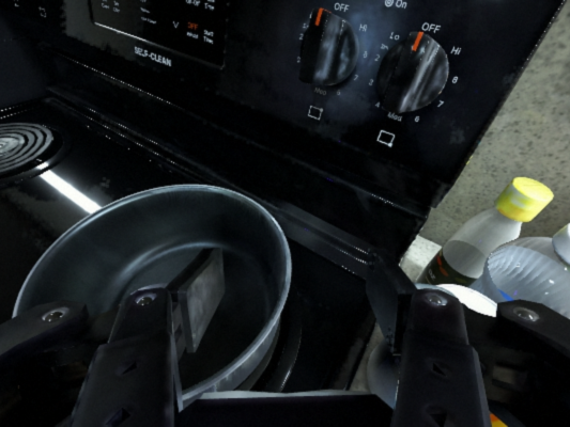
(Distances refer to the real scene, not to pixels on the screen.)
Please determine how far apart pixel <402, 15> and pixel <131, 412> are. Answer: 25.9 centimetres
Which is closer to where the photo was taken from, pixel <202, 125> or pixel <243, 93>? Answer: pixel <243, 93>
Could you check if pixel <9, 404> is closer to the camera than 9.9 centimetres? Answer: yes
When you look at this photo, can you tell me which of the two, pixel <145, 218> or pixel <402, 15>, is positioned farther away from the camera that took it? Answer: pixel <145, 218>
